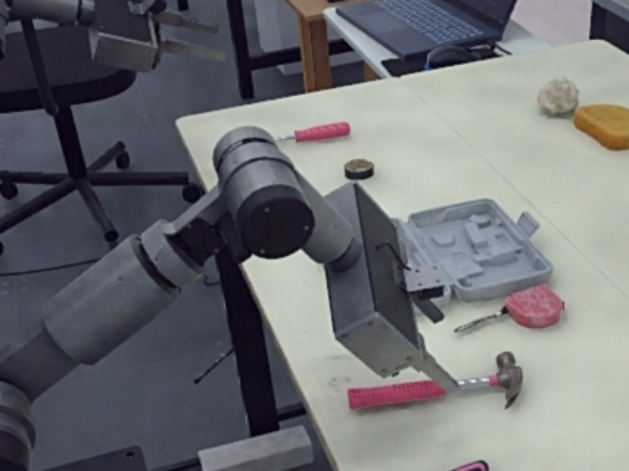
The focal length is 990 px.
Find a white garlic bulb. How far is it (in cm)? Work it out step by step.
Position in the image: (559, 100)
Edges: (543, 84), (575, 106)
Size in the image = √((575 - 543)² + (106 - 84)²) = 39 px
True size ≈ 6.0 cm
Depth = focal length · true size / size in the image = 990 · 6.0 / 39 = 152.3 cm
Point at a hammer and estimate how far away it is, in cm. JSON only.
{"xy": [380, 392], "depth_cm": 100.3}
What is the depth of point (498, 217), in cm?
127.5
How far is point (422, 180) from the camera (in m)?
1.40
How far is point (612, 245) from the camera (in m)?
1.23
